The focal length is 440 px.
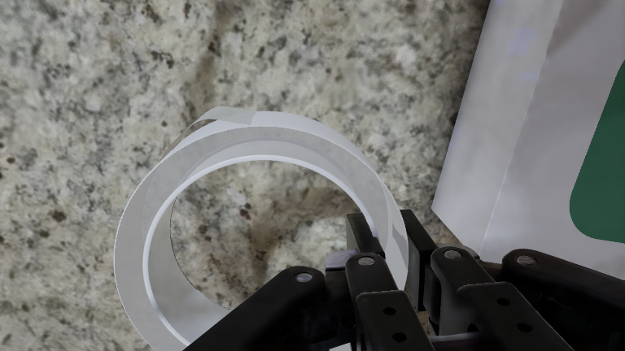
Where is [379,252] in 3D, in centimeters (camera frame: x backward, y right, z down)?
(-13.5, 2.1, 2.4)

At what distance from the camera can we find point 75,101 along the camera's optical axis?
0.768 feet

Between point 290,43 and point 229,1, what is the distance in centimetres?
3.7

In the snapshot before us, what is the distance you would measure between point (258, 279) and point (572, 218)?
0.578 feet

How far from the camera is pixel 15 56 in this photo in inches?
8.87

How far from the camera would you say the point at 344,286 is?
0.12 metres

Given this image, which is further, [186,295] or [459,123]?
[459,123]

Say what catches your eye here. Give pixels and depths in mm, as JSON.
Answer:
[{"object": "tape", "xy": [146, 288], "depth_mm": 145}]

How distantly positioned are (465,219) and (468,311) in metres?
0.13

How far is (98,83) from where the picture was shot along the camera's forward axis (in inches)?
9.14

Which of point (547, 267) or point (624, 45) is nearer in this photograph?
point (547, 267)

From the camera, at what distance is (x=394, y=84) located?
9.59 inches

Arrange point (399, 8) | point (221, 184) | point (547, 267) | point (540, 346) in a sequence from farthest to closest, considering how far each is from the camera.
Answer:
point (221, 184)
point (399, 8)
point (547, 267)
point (540, 346)

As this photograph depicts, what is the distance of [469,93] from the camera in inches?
9.41

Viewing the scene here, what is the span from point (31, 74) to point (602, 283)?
0.859ft

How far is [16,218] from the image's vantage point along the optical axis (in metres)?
0.25

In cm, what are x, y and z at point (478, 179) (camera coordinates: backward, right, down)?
(-21.5, 8.2, 0.2)

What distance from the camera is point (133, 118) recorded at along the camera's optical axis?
0.24 meters
